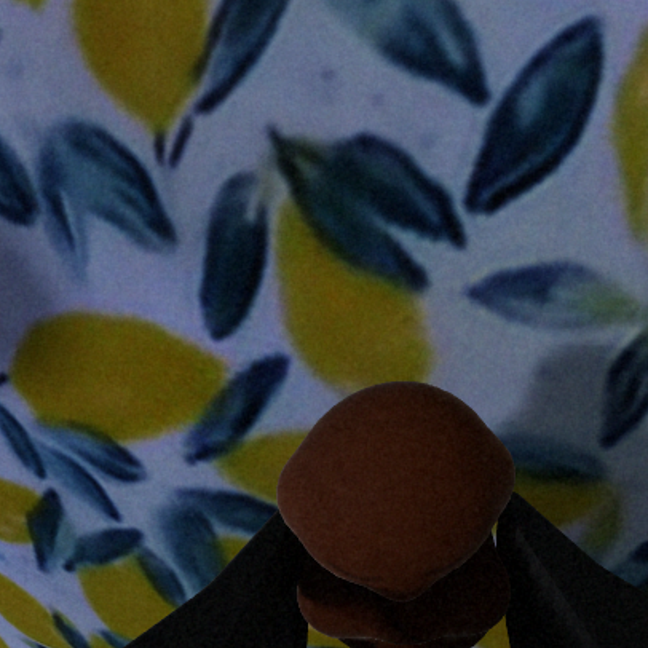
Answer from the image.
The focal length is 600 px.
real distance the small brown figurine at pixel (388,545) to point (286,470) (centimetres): 2
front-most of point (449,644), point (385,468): point (385,468)
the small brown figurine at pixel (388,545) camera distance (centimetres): 7
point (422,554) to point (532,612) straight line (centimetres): 4
